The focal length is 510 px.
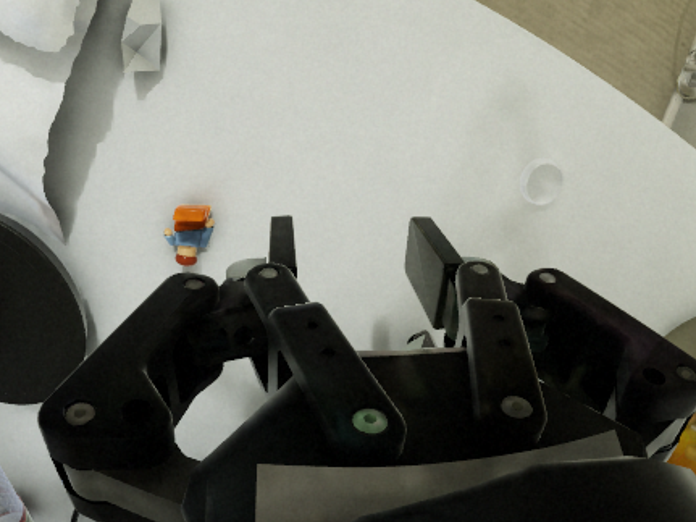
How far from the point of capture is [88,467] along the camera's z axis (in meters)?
0.07

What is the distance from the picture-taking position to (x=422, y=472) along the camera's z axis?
7.2 centimetres

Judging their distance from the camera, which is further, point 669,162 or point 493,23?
point 669,162

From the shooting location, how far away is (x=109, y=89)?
22.1 centimetres

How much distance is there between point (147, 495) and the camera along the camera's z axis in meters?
0.07

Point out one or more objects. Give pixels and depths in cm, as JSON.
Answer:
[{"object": "small toy figurine", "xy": [191, 217], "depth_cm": 24.0}]

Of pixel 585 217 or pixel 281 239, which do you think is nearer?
pixel 281 239

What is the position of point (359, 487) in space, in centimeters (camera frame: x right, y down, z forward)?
(0.2, 3.3, 6.9)

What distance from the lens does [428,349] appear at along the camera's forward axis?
0.11 meters

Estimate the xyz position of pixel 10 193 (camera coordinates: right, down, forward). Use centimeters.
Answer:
(-18.1, -3.3, 23.0)

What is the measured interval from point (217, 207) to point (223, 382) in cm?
11.6

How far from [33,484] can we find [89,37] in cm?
35.7

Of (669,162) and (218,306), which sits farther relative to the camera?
(669,162)

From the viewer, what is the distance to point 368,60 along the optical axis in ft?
0.76

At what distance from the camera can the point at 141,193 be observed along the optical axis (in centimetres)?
24.7

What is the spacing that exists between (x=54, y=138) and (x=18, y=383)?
0.16m

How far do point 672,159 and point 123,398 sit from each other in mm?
329

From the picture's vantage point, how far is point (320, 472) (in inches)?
2.76
